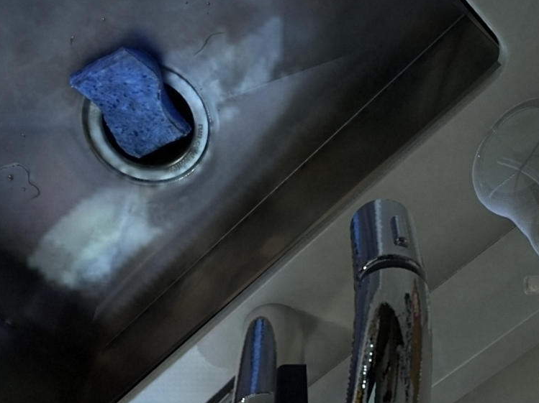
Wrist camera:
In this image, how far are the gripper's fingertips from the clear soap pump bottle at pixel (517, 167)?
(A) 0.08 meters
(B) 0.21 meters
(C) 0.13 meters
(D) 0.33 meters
D
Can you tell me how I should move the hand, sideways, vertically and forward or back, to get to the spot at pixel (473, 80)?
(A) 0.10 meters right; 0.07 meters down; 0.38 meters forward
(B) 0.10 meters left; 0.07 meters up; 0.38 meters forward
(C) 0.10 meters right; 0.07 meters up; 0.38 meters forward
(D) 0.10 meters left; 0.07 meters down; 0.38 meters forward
C
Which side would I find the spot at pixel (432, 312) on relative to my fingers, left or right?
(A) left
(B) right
B
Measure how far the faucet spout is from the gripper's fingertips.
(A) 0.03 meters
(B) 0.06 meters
B
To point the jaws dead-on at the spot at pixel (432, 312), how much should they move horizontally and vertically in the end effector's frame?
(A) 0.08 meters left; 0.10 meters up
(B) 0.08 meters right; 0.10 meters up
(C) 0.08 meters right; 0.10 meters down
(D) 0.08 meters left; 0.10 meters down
C
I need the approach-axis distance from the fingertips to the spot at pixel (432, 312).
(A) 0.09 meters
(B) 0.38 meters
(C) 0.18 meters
B
